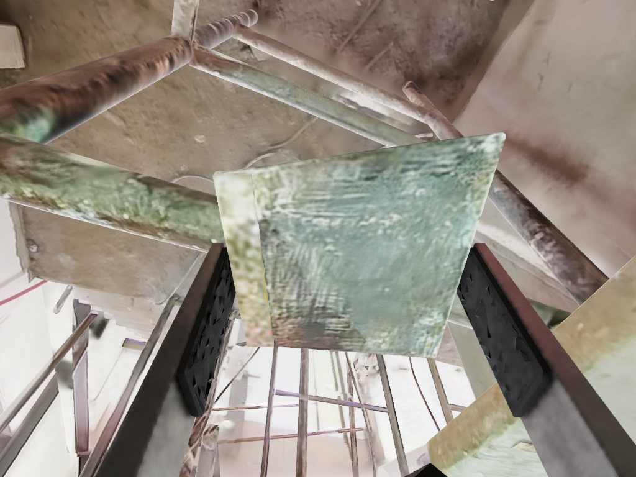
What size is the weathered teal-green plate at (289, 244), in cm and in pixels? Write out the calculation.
True size: about 8.8 cm
Edge pixels: (232, 277), (472, 244)
Apparent size = sqrt((472 - 232)^2 + (277 - 244)^2) = 242 px
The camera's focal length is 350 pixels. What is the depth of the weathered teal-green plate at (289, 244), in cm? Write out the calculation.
Distance = focal length * true size / apparent size = 350 * 8.8 / 242 = 12.7 cm
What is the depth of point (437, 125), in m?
0.907
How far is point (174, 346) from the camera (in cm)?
9.0
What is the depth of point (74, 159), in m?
0.216
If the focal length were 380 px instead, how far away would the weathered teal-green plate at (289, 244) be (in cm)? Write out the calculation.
Distance = focal length * true size / apparent size = 380 * 8.8 / 242 = 13.8 cm
